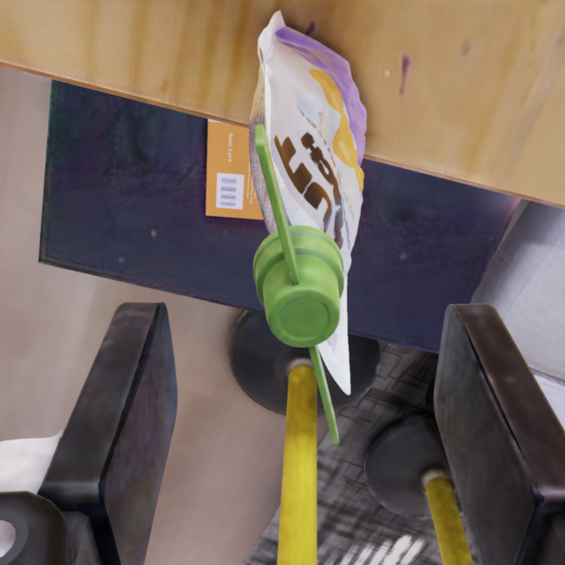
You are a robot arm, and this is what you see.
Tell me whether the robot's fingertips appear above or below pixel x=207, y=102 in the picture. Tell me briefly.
The robot's fingertips appear below pixel x=207, y=102 in the picture.

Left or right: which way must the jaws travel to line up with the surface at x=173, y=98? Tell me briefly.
Left, no doubt.

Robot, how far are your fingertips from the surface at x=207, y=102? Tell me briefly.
It measures 14.2 centimetres.

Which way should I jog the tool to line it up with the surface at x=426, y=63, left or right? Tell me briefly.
right

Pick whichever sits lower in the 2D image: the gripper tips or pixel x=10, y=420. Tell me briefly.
In the 2D image, pixel x=10, y=420 appears lower than the gripper tips.

